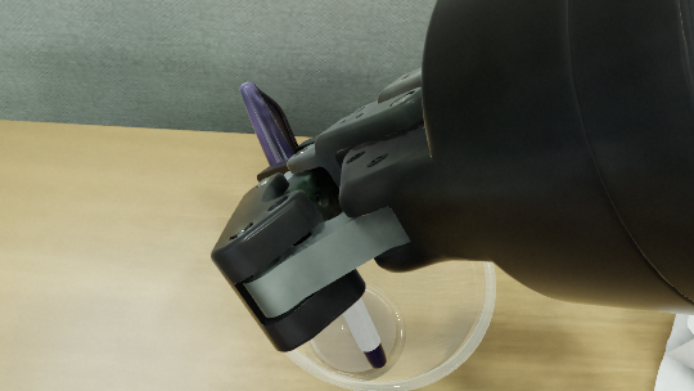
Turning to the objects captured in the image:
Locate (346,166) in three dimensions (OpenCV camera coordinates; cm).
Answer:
(0.0, -0.7, 13.2)

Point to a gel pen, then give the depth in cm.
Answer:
(270, 138), 21.0 cm

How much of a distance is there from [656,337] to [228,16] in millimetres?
323

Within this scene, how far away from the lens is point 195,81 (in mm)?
440

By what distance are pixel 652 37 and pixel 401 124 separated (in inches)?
2.63

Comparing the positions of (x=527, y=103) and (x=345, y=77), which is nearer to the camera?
(x=527, y=103)

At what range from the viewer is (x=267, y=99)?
0.694 ft

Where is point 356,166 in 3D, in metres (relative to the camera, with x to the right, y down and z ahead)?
(0.002, -0.006, 0.125)

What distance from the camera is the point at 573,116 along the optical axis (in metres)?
0.073

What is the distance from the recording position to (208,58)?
1.383 ft

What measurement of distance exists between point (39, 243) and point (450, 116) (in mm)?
280

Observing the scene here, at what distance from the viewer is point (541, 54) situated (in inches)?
2.97

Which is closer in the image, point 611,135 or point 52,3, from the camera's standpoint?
point 611,135

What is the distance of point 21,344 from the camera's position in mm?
274

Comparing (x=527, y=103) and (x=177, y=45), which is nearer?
(x=527, y=103)

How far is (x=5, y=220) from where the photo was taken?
0.307m

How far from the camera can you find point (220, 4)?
1.259 feet
